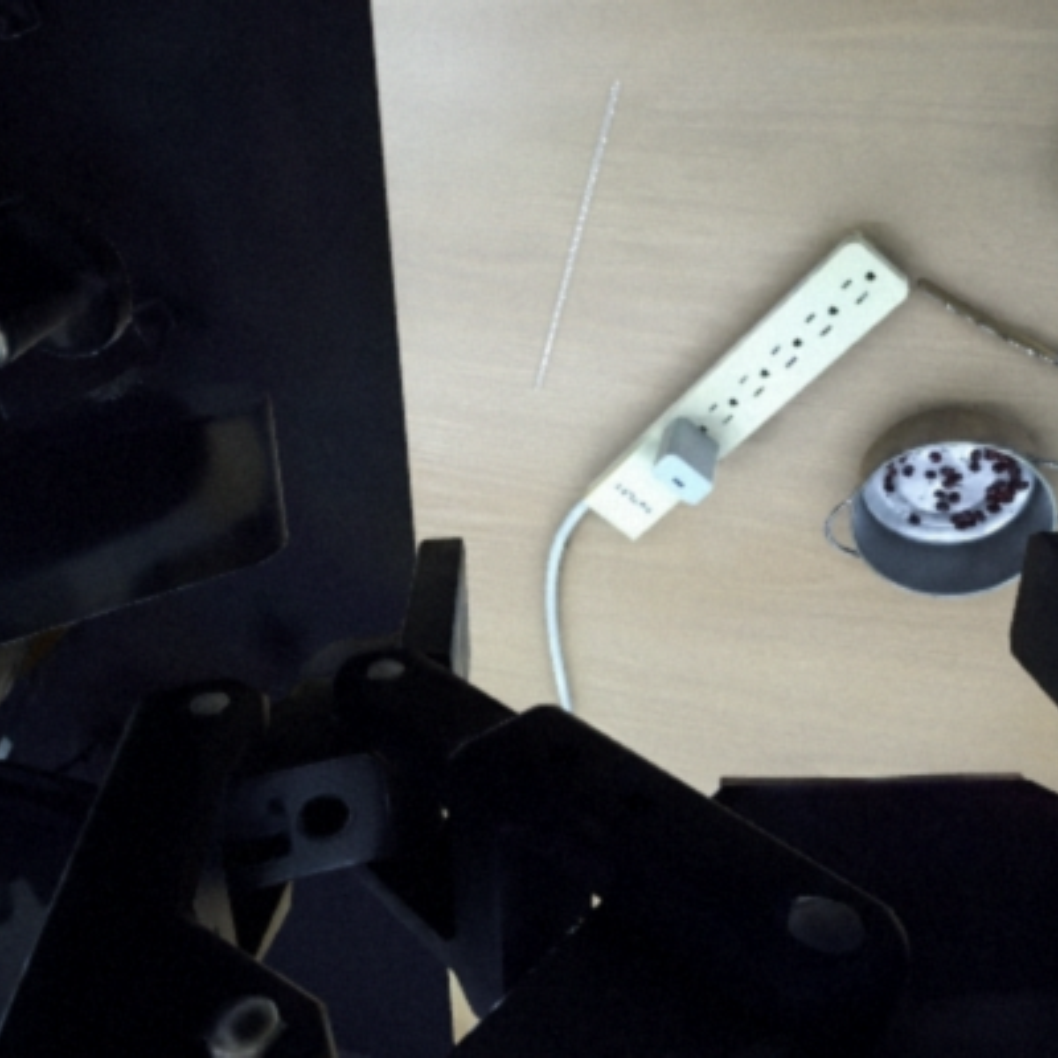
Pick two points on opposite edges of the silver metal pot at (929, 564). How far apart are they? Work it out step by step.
True size ≈ 12.5 cm
Edges: (902, 589), (1009, 423)
Apparent size = √((1009 - 902)² + (589 - 423)²) = 197 px
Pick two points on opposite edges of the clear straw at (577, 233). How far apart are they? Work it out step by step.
True size ≈ 20.9 cm
Edges: (538, 390), (617, 79)
Apparent size = √((617 - 538)² + (390 - 79)²) = 321 px
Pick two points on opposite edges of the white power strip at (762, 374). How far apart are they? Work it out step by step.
True size ≈ 25.2 cm
Edges: (610, 520), (885, 257)
Apparent size = √((885 - 610)² + (520 - 257)²) = 381 px
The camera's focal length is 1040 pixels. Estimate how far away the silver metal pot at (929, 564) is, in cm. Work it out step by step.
Depth = focal length × true size / apparent size = 1040 × 12.5 / 197 = 66.0 cm
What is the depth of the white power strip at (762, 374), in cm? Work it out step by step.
Depth = focal length × true size / apparent size = 1040 × 25.2 / 381 = 68.8 cm
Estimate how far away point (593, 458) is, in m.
0.76
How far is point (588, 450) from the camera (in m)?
0.75
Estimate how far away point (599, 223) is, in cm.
64.7
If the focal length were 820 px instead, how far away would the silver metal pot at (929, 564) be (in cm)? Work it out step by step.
Depth = focal length × true size / apparent size = 820 × 12.5 / 197 = 52.0 cm
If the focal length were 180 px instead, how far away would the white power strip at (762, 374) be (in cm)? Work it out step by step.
Depth = focal length × true size / apparent size = 180 × 25.2 / 381 = 11.9 cm
